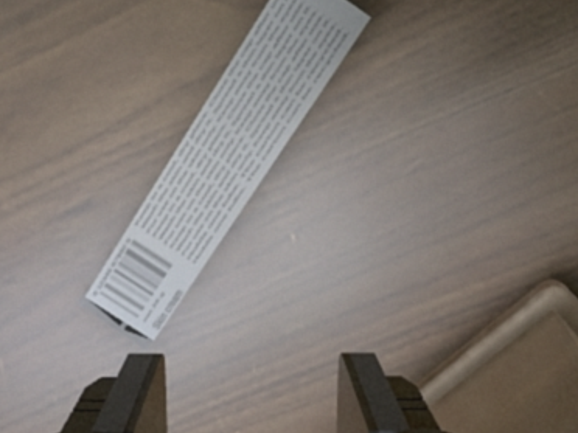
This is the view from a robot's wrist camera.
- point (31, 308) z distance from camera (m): 0.33
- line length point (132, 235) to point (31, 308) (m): 0.07
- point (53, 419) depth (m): 0.34
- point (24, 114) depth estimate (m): 0.31
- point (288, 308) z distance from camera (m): 0.32
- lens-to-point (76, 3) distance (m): 0.30
